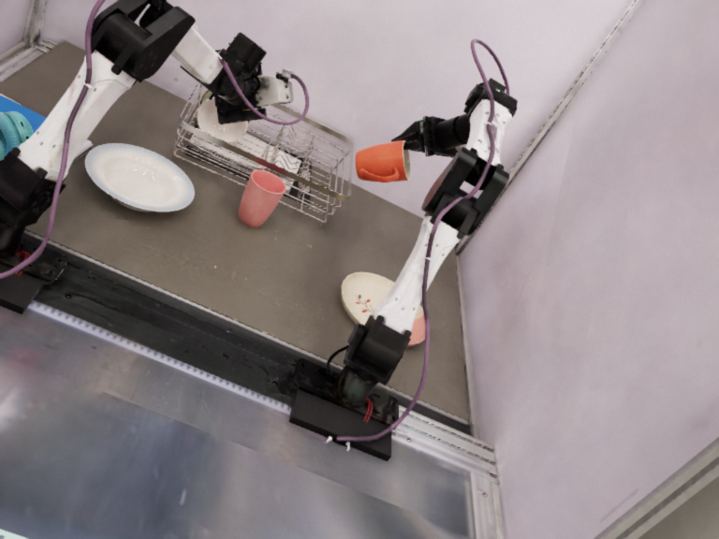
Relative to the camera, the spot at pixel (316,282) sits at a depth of 1.4 m.
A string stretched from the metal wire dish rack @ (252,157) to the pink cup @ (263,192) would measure 0.1 m.
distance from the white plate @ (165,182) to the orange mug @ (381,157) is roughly 0.4 m
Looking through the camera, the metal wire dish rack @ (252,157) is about 1.5 m away.
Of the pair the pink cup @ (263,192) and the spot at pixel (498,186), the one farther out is the pink cup @ (263,192).
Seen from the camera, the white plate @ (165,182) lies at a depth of 1.4 m.
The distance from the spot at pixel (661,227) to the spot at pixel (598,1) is 0.7 m.
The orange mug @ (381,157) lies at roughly 1.4 m from the camera.
